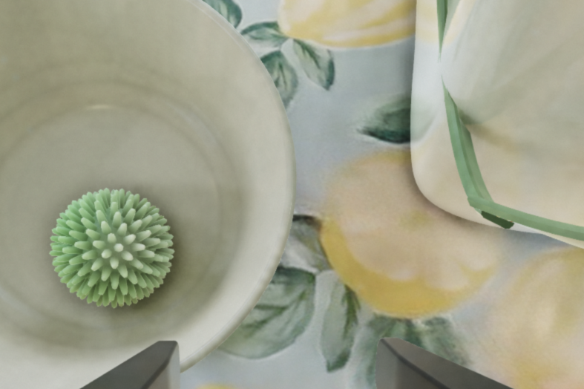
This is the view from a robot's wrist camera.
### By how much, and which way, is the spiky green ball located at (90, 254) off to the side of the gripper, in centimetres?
Left 5.9 cm.

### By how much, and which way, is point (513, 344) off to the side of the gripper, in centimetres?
Right 11.0 cm.

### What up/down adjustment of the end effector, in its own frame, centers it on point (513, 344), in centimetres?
Down 4.9 cm.

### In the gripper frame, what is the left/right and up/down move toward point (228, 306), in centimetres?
Left 1.2 cm; down 1.2 cm.

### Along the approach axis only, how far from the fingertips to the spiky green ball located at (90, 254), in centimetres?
Approximately 7.4 cm.

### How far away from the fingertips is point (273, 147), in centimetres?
Approximately 8.9 cm.

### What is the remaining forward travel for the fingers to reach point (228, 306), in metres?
Approximately 0.062 m.

